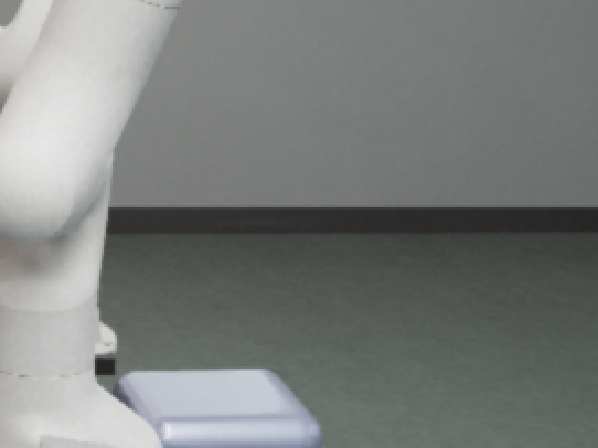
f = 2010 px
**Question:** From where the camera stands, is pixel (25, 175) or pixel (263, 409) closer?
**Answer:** Pixel (25, 175).

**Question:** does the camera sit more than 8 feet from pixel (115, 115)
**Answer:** No.

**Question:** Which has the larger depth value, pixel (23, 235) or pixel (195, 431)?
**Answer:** Pixel (195, 431).

